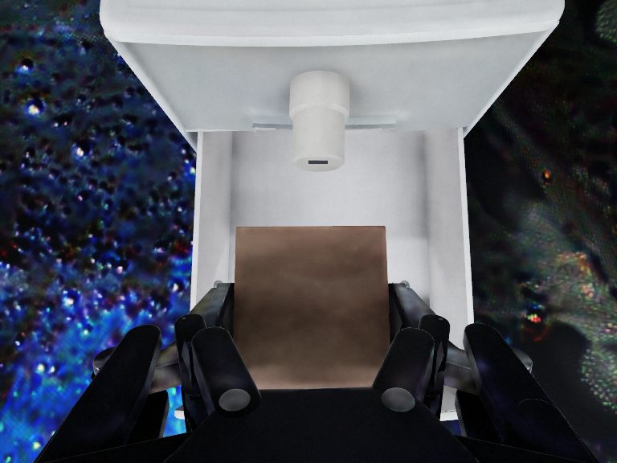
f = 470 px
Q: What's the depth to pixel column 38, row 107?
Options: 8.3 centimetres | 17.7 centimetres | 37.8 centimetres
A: 37.8 centimetres
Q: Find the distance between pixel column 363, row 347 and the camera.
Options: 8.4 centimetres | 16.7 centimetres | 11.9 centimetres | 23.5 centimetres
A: 16.7 centimetres
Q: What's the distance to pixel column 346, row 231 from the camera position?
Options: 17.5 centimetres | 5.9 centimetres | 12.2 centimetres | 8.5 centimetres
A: 17.5 centimetres
